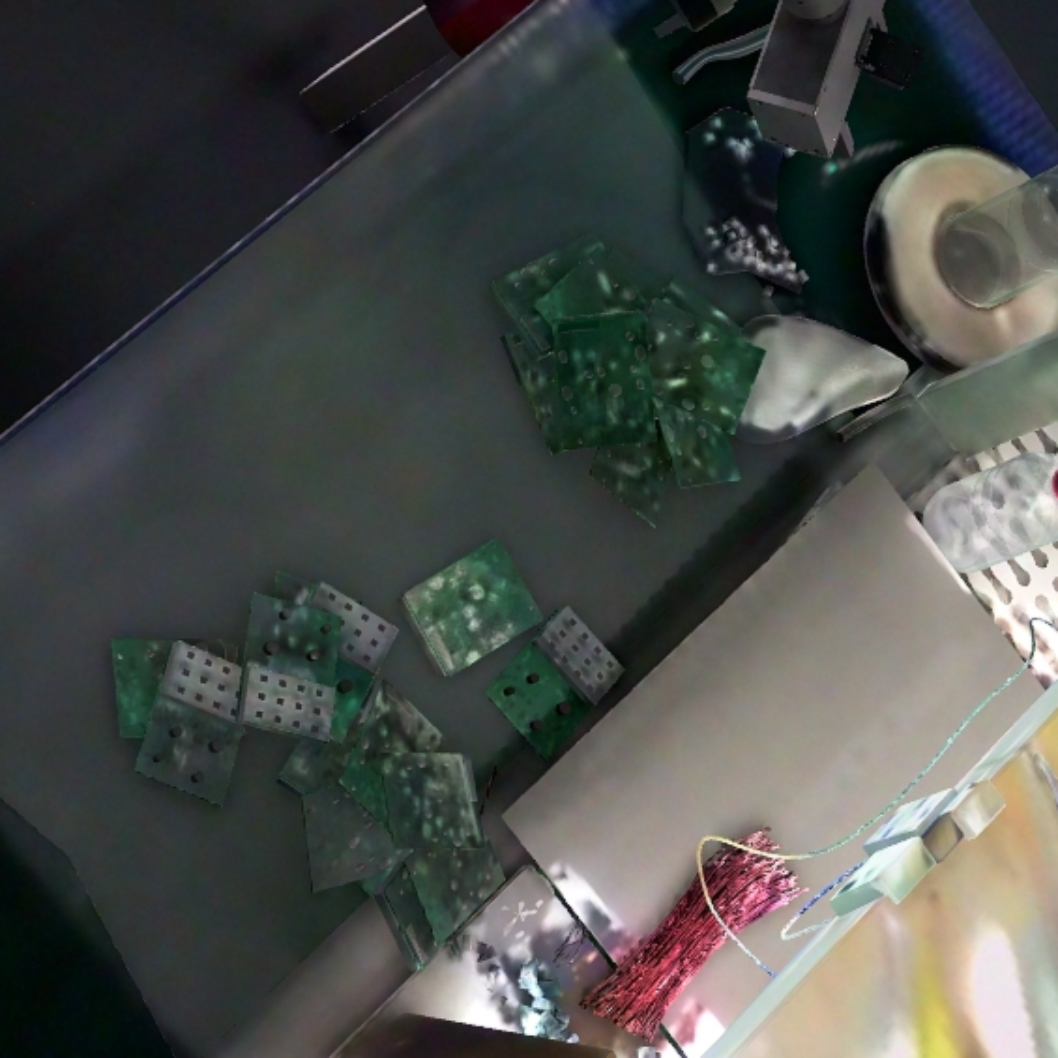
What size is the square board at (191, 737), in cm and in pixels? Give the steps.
True span ≈ 7.9 cm
Edge pixels: (176, 788), (216, 657)
Span in pixels = √((216 − 176)² + (788 − 657)²) = 137 px
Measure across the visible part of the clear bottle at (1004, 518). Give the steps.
True span ≈ 5.7 cm
Edge pixels: (984, 470), (1020, 554)
Span in pixels = √((1020 − 984)² + (554 − 470)²) = 91 px
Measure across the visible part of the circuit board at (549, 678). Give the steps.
True span ≈ 5.6 cm
Edge pixels: (519, 651), (587, 711)
Span in pixels = √((587 − 519)² + (711 − 651)²) = 91 px
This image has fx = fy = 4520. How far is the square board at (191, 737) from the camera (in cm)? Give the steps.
Depth = focal length × true span ÷ span in pixels = 4520 × 7.9 ÷ 137 = 260.6 cm
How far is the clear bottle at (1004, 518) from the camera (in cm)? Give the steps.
Depth = focal length × true span ÷ span in pixels = 4520 × 5.7 ÷ 91 = 283.1 cm
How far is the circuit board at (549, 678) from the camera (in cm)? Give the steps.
Depth = focal length × true span ÷ span in pixels = 4520 × 5.6 ÷ 91 = 278.2 cm
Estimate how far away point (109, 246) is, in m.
3.47
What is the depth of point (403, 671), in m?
2.65
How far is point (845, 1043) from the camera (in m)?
2.09
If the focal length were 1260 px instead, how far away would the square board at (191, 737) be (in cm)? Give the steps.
Depth = focal length × true span ÷ span in pixels = 1260 × 7.9 ÷ 137 = 72.7 cm
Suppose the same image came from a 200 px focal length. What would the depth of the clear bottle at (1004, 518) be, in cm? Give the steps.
Depth = focal length × true span ÷ span in pixels = 200 × 5.7 ÷ 91 = 12.5 cm
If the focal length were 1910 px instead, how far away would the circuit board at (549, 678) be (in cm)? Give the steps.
Depth = focal length × true span ÷ span in pixels = 1910 × 5.6 ÷ 91 = 117.5 cm
